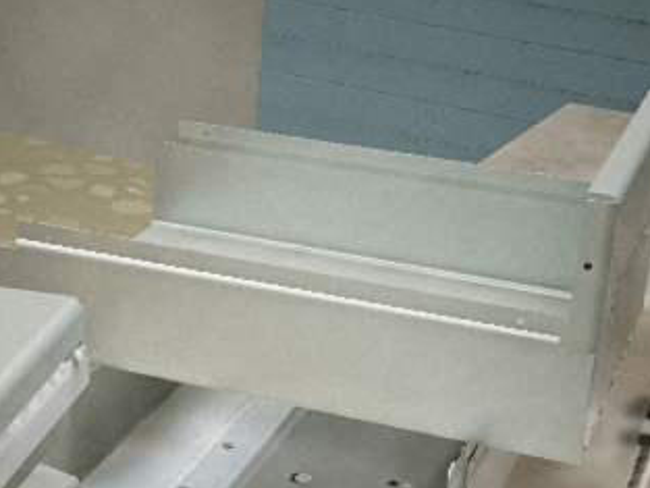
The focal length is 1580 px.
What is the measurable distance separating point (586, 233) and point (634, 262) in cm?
10.4

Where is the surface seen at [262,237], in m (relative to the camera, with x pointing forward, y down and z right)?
(0.812, -0.003, -0.032)

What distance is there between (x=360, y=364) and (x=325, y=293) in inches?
1.22

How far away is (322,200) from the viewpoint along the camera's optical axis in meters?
0.80

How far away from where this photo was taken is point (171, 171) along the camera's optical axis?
2.681 feet

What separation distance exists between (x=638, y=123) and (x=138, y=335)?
224 millimetres

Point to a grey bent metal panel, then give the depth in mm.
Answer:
(549, 262), 769 mm

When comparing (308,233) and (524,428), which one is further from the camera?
(308,233)

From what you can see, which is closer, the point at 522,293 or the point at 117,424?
the point at 117,424

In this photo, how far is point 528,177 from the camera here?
75.8 centimetres

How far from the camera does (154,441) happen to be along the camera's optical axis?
727mm

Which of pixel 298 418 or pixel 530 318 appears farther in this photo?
pixel 298 418

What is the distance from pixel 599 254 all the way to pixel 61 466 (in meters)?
0.25

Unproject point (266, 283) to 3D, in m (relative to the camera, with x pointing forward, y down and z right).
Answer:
(0.622, 0.015, -0.023)

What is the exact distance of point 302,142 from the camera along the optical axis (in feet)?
2.59

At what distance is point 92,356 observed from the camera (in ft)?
2.16

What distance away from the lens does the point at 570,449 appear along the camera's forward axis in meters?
0.60

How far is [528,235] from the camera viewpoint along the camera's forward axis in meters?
0.77
